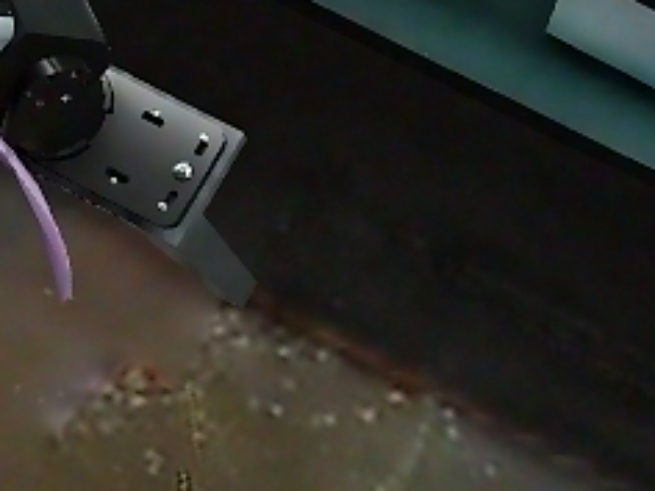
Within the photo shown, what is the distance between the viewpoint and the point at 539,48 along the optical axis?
1.924 ft

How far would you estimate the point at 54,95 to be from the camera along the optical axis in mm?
479

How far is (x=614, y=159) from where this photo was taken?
1.925ft

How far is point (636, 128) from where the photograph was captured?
573 millimetres

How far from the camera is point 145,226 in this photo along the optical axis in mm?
576

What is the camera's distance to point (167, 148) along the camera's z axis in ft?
1.883

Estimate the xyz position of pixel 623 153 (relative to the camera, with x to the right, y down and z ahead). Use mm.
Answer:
(184, -57, 570)

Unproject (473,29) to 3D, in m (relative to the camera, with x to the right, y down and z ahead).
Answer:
(0.093, -0.139, 0.591)

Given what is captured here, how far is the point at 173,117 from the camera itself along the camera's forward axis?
577mm

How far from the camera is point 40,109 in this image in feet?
1.595

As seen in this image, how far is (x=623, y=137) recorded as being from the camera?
572 mm
